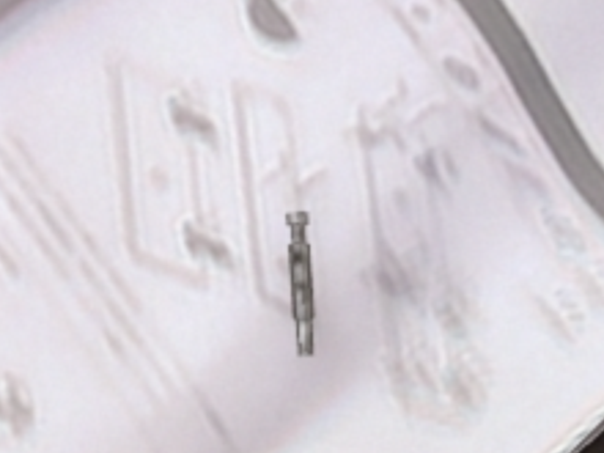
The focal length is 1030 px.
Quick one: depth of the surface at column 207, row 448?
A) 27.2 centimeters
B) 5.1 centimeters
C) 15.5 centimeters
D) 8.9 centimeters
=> A) 27.2 centimeters
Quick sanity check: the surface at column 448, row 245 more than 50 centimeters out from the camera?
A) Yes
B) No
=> B) No
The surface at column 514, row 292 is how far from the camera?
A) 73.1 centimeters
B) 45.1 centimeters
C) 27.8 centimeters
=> C) 27.8 centimeters
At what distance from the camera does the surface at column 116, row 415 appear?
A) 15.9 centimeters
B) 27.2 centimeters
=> B) 27.2 centimeters
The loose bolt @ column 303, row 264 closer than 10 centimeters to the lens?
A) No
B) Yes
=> A) No
